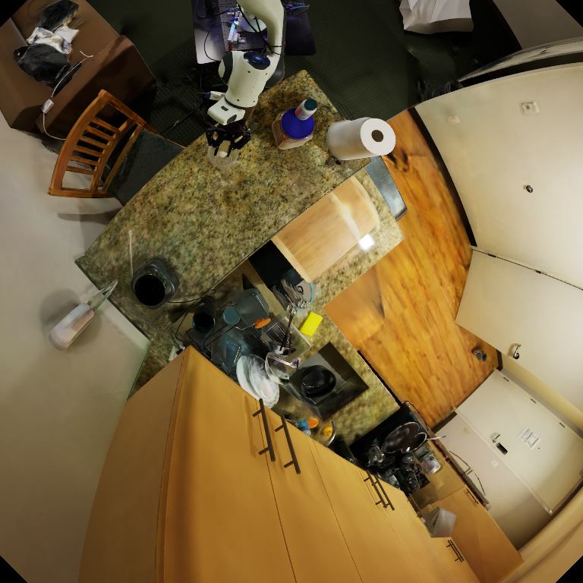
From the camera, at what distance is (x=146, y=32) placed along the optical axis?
3.961 ft

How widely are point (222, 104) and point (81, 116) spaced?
66.1cm

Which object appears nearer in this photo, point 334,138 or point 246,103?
point 246,103

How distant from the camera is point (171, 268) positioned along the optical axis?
1016 mm

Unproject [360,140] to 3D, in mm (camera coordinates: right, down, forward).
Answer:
(216, -476, 741)

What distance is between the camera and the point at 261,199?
3.303 ft

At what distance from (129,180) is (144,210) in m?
0.410

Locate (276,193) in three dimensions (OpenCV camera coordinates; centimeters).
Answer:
(-5.8, -38.1, 101.2)

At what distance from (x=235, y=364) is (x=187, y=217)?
77.2 centimetres

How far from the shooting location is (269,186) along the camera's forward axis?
0.996 m

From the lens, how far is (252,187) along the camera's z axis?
984mm

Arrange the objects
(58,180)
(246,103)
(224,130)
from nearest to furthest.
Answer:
(246,103) < (224,130) < (58,180)

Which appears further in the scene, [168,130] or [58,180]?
[168,130]

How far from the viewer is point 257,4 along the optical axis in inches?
15.20

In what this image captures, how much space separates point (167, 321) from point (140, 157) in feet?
2.729

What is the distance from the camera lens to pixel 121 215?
0.897 metres

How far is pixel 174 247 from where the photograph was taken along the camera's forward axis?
0.992 meters
